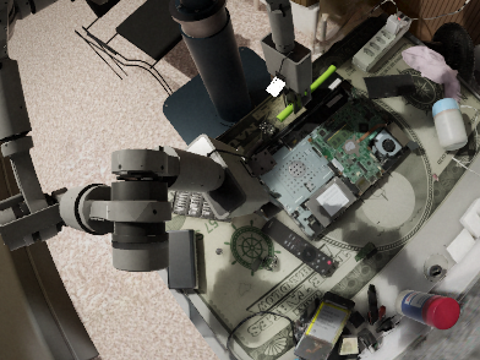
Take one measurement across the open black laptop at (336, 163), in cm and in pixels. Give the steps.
Physical span ~ 24.1 cm
Endpoints: (297, 117), (362, 195)
Span in pixels = sqrt((362 - 297)**2 + (195 - 117)**2) = 102 px
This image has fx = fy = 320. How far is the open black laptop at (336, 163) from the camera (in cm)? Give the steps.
Distance = focal length * physical span / span in pixels = 320 * 24.1 / 102 = 75.6 cm
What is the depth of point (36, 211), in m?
0.391
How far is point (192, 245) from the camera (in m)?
0.683
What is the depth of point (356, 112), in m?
0.730
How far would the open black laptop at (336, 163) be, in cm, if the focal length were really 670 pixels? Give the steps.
Distance = focal length * physical span / span in pixels = 670 * 24.1 / 102 = 158.3 cm
